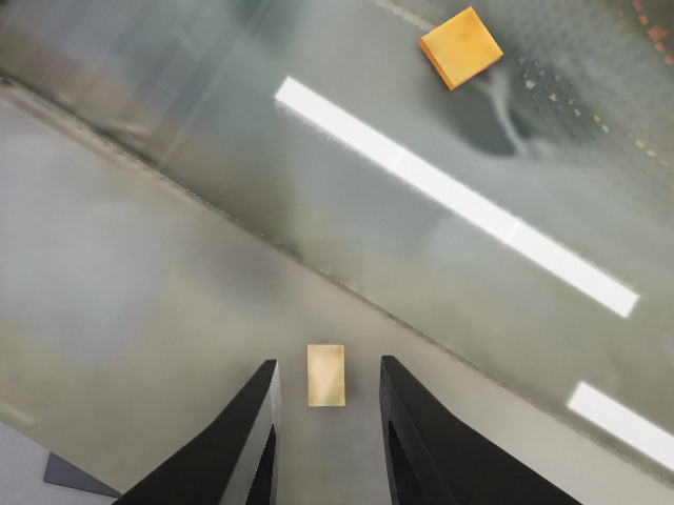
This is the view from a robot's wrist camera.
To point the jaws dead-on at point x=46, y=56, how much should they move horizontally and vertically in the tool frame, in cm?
Move 7.6 cm left and 6.9 cm up.

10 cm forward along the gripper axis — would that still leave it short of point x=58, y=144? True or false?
False.

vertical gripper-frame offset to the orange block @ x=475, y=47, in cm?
The orange block @ x=475, y=47 is 7.1 cm up.

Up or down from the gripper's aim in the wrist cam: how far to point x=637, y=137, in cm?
Approximately 4.8 cm up.

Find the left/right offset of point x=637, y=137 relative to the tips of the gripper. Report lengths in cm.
Estimate: 8.8 cm right.

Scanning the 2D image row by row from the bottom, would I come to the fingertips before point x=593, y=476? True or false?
False.

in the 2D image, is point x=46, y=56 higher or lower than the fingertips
Point x=46, y=56 is higher in the 2D image.

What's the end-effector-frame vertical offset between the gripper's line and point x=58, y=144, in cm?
4.6 cm up.

